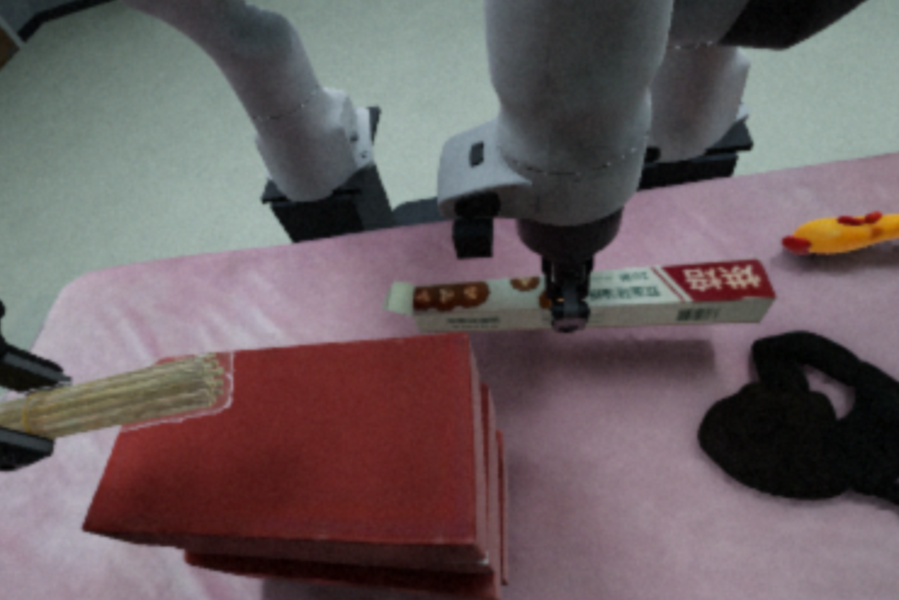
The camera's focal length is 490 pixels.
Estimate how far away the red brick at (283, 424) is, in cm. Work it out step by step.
True span ≈ 12.2 cm
Edges: (283, 347), (283, 551)
Span in the image = 551 - 347 = 204 px
Depth = focal length * true span / span in the image = 490 * 12.2 / 204 = 29.3 cm
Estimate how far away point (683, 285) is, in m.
0.414
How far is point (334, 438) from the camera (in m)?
0.282
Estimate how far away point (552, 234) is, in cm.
33.1
